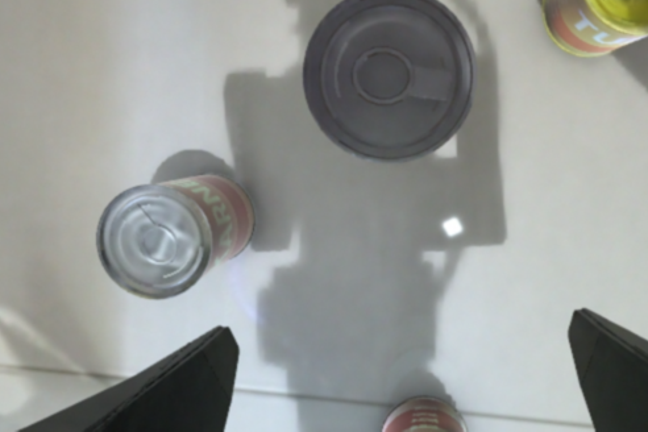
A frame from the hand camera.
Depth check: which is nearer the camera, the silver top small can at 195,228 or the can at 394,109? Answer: can
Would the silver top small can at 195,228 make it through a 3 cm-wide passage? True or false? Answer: false
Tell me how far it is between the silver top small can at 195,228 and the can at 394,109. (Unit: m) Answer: 0.131
